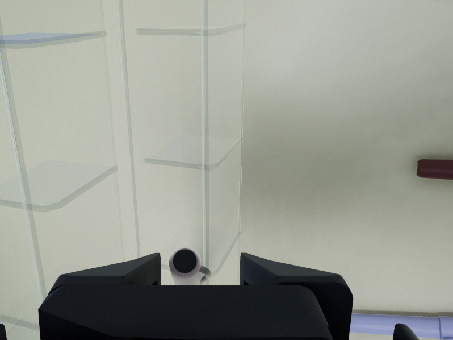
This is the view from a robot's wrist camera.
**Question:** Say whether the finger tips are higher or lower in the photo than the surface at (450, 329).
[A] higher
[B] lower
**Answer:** [A]

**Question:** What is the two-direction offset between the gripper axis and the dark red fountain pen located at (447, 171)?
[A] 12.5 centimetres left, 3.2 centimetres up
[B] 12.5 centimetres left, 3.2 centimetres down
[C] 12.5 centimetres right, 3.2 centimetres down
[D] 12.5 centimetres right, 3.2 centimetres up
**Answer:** [D]

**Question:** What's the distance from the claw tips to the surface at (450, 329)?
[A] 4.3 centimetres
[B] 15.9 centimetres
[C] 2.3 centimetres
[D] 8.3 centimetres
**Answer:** [B]

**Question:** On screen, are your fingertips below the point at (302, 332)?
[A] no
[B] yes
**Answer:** [A]

